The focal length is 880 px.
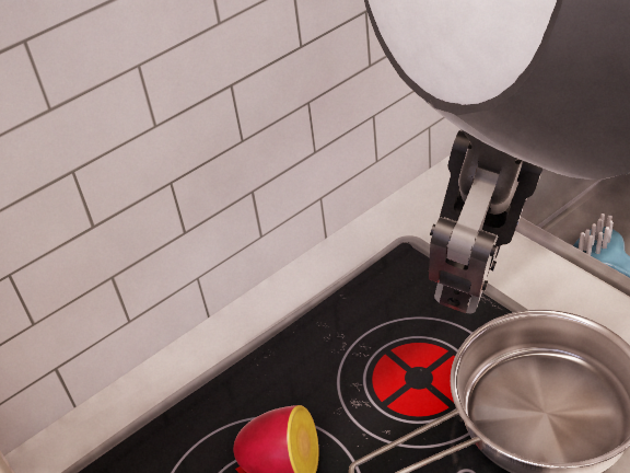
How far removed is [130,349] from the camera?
525 mm

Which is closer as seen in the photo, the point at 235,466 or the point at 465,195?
the point at 465,195

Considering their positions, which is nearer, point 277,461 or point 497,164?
point 497,164

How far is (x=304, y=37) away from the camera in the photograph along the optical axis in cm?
49.7

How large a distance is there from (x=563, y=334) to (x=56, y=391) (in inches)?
11.38

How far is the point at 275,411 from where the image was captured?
45.2 cm

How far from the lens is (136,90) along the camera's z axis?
43.7 centimetres

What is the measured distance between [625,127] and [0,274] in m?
0.35

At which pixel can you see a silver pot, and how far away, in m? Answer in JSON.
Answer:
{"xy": [586, 372], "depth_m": 0.490}

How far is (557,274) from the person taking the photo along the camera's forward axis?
554 millimetres

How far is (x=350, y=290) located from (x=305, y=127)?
107 millimetres

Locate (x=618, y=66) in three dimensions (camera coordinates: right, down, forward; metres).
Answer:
(0.051, -0.029, 0.149)

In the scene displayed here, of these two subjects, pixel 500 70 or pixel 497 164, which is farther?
pixel 497 164

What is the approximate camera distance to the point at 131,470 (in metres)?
0.48

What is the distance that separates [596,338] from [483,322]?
6.9cm

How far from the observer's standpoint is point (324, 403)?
0.50 metres

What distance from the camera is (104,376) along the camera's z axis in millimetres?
521

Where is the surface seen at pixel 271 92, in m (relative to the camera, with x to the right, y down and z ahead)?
(-0.025, -0.082, 0.500)
